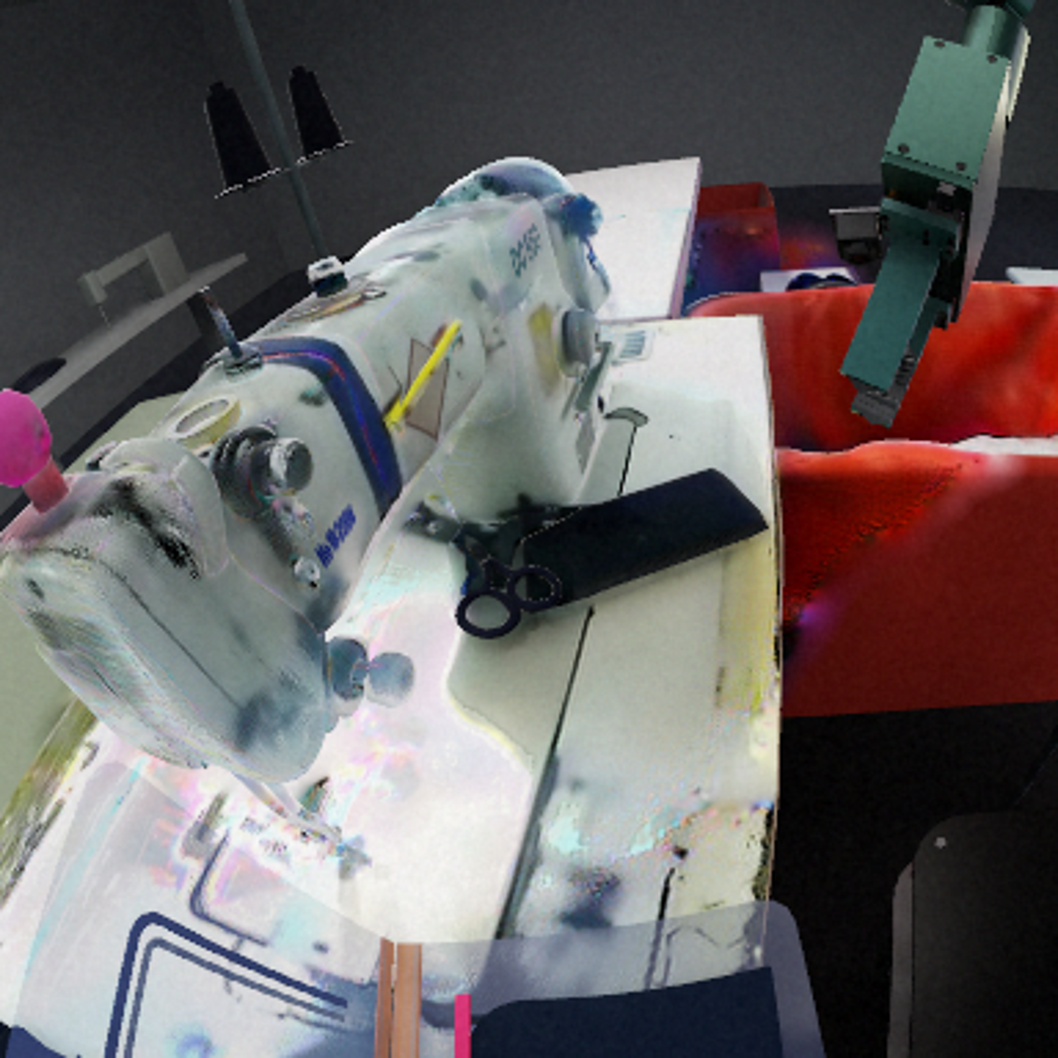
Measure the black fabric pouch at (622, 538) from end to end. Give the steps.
Actual size: about 16.0 cm
Edge pixels: (543, 567), (743, 494)
Size in the image = sqrt((743 - 543)^2 + (567 - 494)^2) = 213 px
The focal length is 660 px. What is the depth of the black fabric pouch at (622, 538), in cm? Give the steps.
Depth = focal length * actual size / size in the image = 660 * 16.0 / 213 = 49.6 cm
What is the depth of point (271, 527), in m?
0.225
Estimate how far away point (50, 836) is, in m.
0.363
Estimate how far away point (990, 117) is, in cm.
20.2
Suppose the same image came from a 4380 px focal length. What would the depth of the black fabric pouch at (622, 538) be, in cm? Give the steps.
Depth = focal length * actual size / size in the image = 4380 * 16.0 / 213 = 329.0 cm
